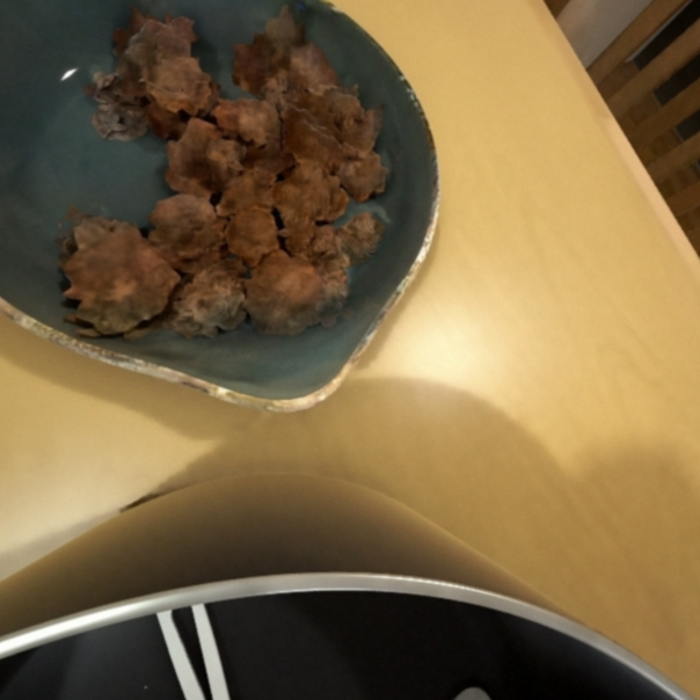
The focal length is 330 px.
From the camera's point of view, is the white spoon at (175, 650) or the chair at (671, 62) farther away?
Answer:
The chair
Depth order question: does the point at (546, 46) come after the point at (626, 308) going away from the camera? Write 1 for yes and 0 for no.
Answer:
1
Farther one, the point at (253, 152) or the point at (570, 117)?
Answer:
The point at (570, 117)
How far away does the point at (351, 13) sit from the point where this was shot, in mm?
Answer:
Approx. 195 millimetres
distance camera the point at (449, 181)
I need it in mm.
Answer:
Approx. 186 millimetres
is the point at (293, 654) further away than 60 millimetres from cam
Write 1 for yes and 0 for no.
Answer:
1
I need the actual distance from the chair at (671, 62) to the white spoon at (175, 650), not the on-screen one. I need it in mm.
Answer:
Approx. 588 millimetres
